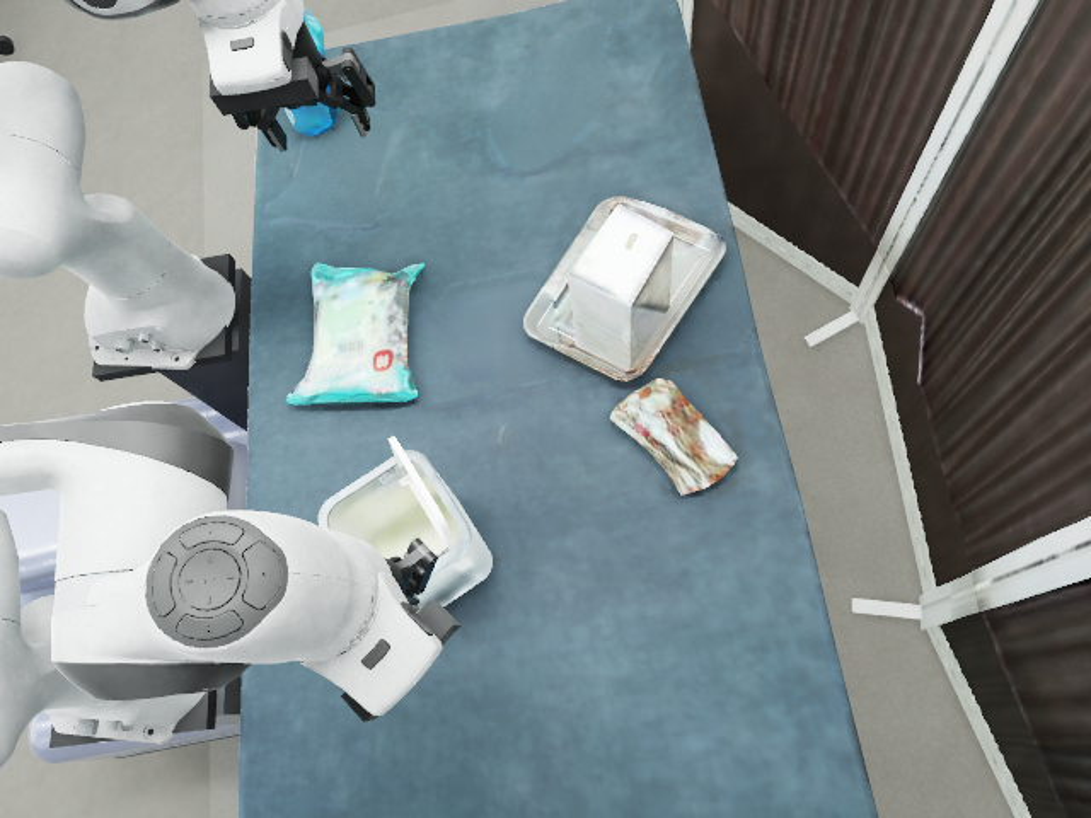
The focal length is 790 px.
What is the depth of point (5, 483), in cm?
46.8
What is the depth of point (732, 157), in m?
1.734
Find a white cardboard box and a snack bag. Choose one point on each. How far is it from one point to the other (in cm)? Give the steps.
White cardboard box: pixel (612, 270), depth ≈ 90.1 cm
Snack bag: pixel (686, 457), depth ≈ 97.8 cm
Gap in the image plane ≈ 23.9 cm
Depth gap = 97.8 − 90.1 = 7.7 cm
Total distance = √(gap in the image plane² + depth gap²) = √(23.9² + 7.7²) = 25.1 cm
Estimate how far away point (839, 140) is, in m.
1.450
